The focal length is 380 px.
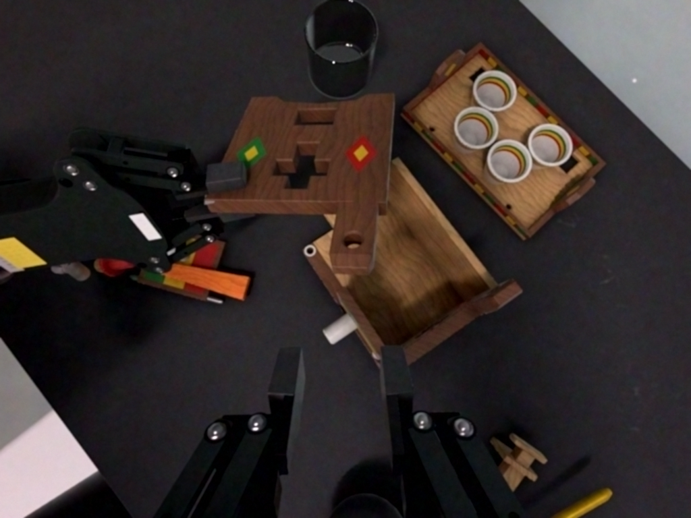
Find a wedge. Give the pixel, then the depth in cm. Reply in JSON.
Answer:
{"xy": [195, 276], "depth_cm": 33.5}

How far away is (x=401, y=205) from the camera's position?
321 millimetres

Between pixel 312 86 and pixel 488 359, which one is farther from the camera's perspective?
pixel 312 86

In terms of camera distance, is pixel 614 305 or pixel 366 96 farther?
pixel 614 305

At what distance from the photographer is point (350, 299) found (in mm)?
260

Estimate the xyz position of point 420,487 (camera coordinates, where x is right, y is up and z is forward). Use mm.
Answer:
(17, -53, 88)

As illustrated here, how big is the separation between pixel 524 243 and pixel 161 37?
41.6 centimetres

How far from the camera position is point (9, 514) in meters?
0.76

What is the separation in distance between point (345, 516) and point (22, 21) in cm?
55.0

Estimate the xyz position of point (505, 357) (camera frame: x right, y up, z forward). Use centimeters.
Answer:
(14.7, -9.0, 34.8)

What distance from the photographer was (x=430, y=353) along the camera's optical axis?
347 millimetres

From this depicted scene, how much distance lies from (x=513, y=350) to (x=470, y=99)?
247mm

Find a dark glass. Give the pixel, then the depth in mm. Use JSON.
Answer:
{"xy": [346, 62], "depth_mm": 325}

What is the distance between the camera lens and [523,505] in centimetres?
33.0

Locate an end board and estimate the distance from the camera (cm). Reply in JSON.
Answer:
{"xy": [258, 144], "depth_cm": 22.6}

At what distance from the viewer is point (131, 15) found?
1.274 ft

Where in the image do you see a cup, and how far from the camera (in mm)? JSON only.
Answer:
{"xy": [492, 91], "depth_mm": 366}

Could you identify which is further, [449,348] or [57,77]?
[57,77]

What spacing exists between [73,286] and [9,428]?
1032mm

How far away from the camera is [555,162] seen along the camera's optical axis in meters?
0.34

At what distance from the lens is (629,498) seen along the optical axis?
1.094 ft
